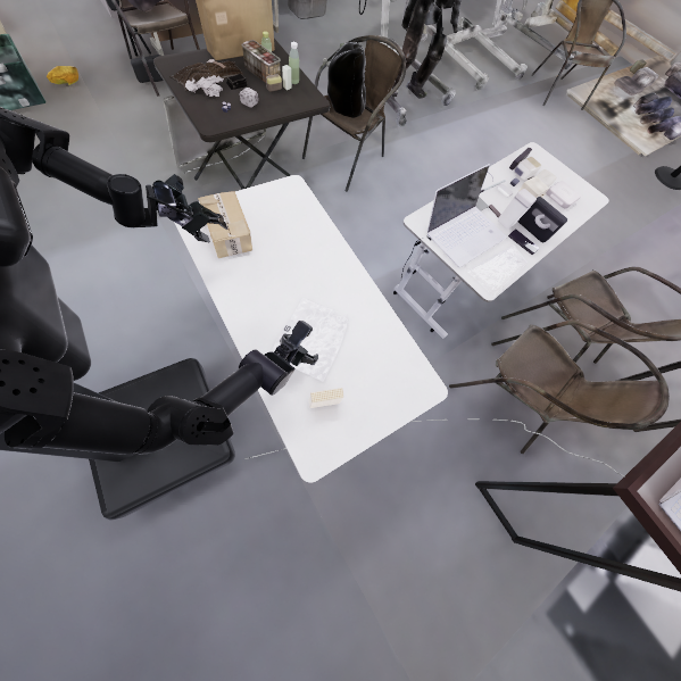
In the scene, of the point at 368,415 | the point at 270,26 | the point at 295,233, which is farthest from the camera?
the point at 270,26

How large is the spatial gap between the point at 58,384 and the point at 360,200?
248.3cm

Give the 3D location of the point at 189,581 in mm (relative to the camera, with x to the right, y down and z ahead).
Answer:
(-695, 1106, 1518)

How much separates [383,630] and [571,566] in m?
1.06

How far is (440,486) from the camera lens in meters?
1.82

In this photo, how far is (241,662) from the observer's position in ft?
4.71

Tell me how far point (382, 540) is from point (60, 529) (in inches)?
60.06

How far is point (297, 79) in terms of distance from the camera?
183.9 centimetres

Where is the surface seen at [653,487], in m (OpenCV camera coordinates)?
(0.969, 0.454, 1.006)

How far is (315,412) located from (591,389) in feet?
4.86

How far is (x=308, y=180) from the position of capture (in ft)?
8.47

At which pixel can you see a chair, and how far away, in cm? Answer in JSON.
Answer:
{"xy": [547, 368], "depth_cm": 172.3}

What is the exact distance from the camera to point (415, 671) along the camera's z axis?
149.8cm

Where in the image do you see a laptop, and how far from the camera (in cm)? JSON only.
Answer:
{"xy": [470, 231], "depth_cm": 163.8}

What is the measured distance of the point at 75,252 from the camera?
2077mm

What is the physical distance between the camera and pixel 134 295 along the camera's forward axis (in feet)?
6.62

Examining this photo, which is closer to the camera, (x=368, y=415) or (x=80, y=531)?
(x=368, y=415)

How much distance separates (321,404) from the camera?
1.06 meters

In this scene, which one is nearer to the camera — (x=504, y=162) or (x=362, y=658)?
(x=362, y=658)
